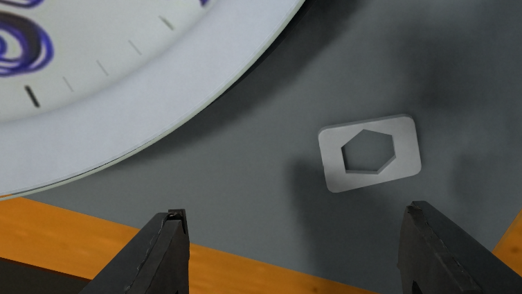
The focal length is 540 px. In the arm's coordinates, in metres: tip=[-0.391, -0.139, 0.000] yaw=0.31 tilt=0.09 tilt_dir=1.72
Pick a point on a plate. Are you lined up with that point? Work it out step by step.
Plate: at (406, 153)
Where the gripper would land: (280, 80)
Offset right in the image ≈ 0.038 m
Offset up in the image ≈ -0.026 m
Image right, in the arm's axes = (cos(yaw), sin(yaw)) = (cos(0.31), sin(0.31)) = (0.952, 0.305)
Image up, in the arm's axes = (-sin(yaw), cos(yaw)) = (-0.305, 0.952)
Move = offset right * image right + offset up * image up = 0.038 * (0.952, 0.305) + (-0.026) * (-0.305, 0.952) = (0.044, -0.013) m
Goal = tip + move = (-0.391, -0.139) + (0.044, -0.013) = (-0.347, -0.152) m
Length of the move = sqrt(0.044^2 + (-0.013)^2) = 0.046 m
Lined up (within 0.02 m)? 0.046 >= 0.02, so no
